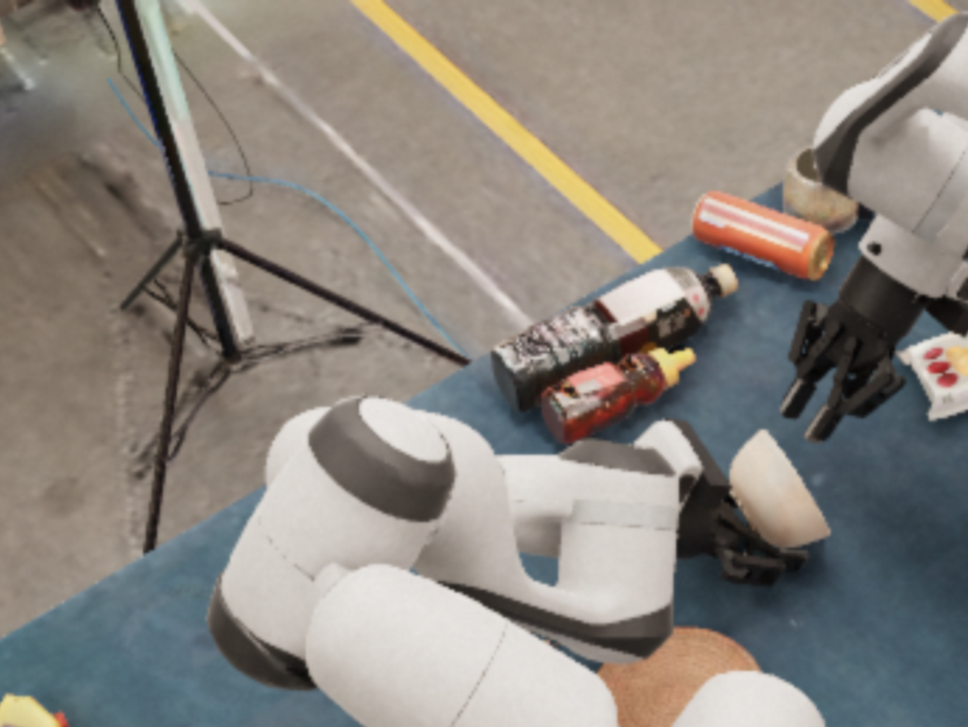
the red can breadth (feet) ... 0.2
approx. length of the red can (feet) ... 0.5
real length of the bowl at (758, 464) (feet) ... 0.3
